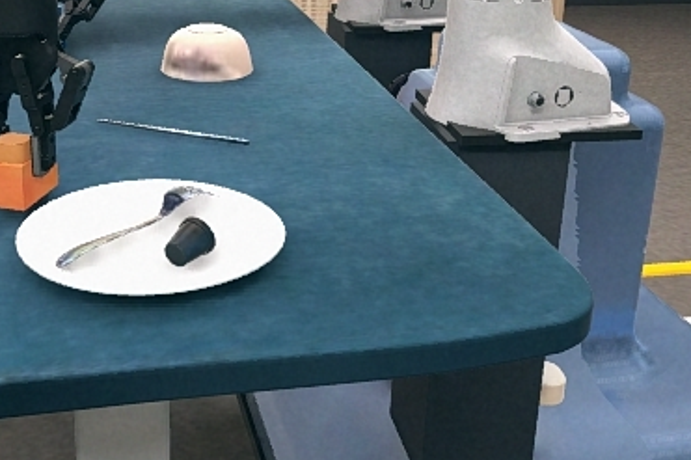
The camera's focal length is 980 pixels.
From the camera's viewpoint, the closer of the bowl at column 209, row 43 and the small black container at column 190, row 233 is the small black container.
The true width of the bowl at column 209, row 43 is 11 centimeters.
